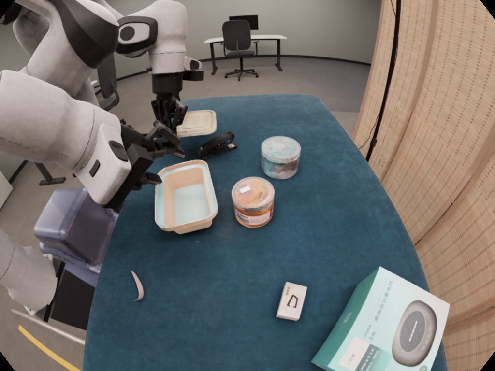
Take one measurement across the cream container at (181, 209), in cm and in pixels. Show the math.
Physical size ≈ 13.3 cm
Edge pixels: (154, 204), (214, 190)
Apparent size = √((214 − 154)² + (204 − 190)²) = 62 px
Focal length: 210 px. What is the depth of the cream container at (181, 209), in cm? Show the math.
Depth = focal length × physical size ÷ apparent size = 210 × 13.3 ÷ 62 = 45.0 cm
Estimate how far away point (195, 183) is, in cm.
51.8
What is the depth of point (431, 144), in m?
0.703
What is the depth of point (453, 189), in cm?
58.6
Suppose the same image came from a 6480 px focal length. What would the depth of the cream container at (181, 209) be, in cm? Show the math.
Depth = focal length × physical size ÷ apparent size = 6480 × 13.3 ÷ 62 = 1390.1 cm
